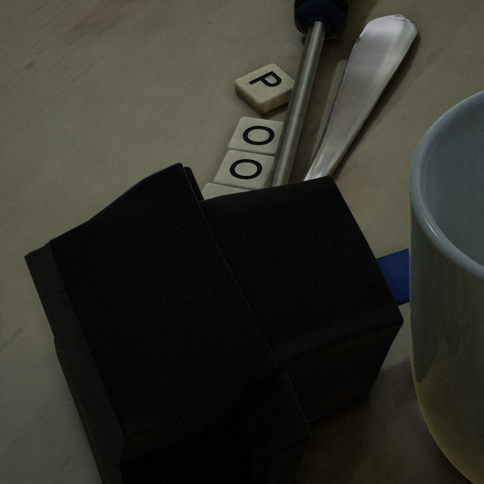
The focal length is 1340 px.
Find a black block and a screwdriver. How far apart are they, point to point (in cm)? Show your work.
Black block: pixel (231, 308), depth ≈ 36.0 cm
Screwdriver: pixel (328, 17), depth ≈ 52.4 cm
Difference across the image ≈ 11.2 cm
Depth difference = 52.4 - 36.0 = 16.4 cm
Distance = √(difference across the image² + depth difference²) = √(11.2² + 16.4²) = 19.9 cm
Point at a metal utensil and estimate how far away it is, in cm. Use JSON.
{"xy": [347, 119], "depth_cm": 49.5}
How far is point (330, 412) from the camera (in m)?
0.404
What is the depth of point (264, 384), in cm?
35.5
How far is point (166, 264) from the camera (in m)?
0.366
